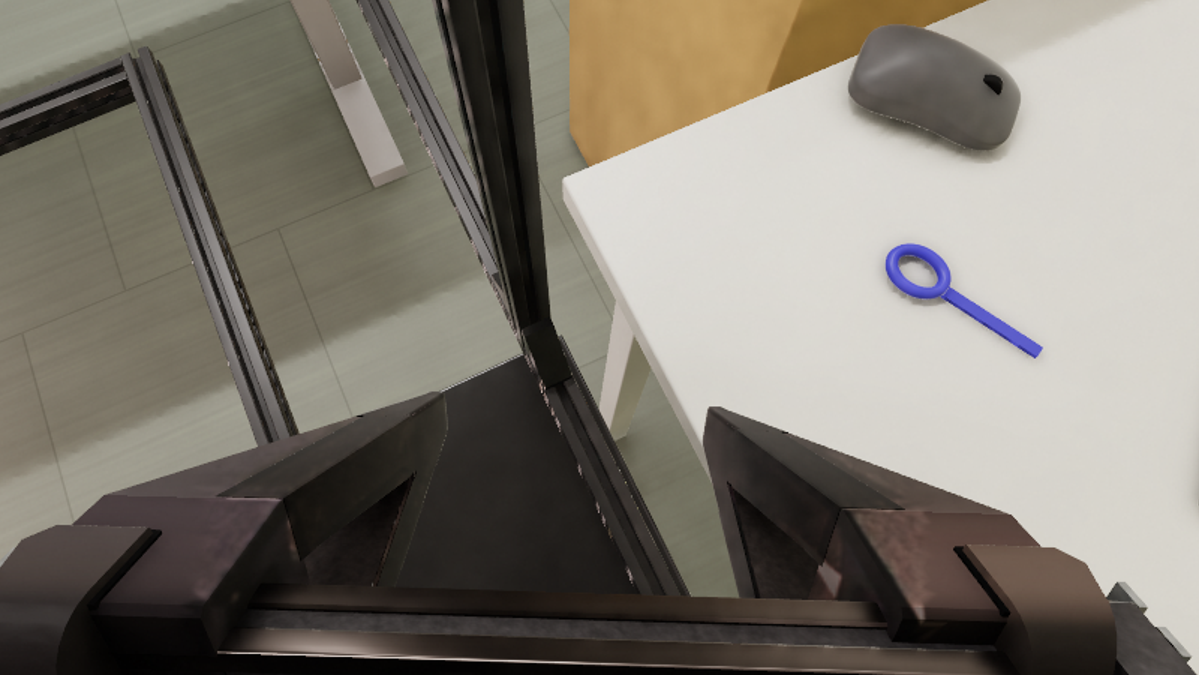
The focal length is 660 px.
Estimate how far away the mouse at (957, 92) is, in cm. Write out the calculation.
Physical span ≈ 11.4 cm
Edge pixels: (858, 55), (1017, 114)
Span in the image = √((1017 − 858)² + (114 − 55)²) = 170 px
Depth = focal length × physical span ÷ span in the image = 660 × 11.4 ÷ 170 = 44.3 cm
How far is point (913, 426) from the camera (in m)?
0.410
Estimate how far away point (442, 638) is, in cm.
8.0
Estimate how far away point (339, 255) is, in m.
1.250
